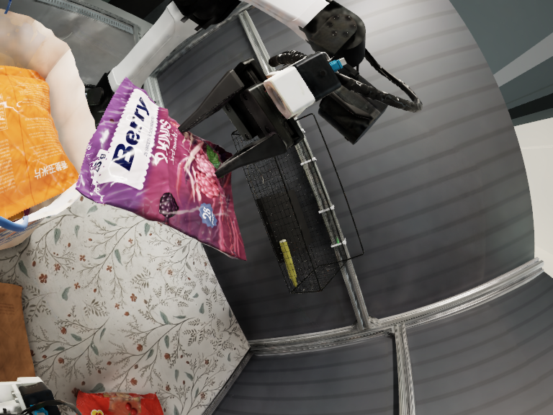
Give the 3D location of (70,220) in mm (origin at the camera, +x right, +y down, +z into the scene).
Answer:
(-390, 25, 360)

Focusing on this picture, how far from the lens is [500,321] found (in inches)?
14.87

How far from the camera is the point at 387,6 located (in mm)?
456

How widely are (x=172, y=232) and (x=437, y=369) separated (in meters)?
0.71

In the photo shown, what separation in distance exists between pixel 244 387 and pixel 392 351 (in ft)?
1.36

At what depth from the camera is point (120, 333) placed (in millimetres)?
375

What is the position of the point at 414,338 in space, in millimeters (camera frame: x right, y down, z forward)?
(347, 331, 503)

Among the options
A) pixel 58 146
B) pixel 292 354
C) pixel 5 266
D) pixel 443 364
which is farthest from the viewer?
pixel 292 354

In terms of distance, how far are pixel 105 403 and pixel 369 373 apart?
0.55 metres

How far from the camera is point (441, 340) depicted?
448 millimetres

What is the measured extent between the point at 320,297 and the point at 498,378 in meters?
0.51

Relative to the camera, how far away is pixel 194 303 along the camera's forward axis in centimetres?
58.9

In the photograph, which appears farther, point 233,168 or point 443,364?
point 443,364

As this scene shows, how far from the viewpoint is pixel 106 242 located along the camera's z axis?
16.71 inches

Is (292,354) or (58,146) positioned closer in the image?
(58,146)

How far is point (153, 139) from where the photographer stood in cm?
17.1

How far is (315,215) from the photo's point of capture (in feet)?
1.96

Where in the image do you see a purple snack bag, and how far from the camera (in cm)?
(161,161), 16.6 cm
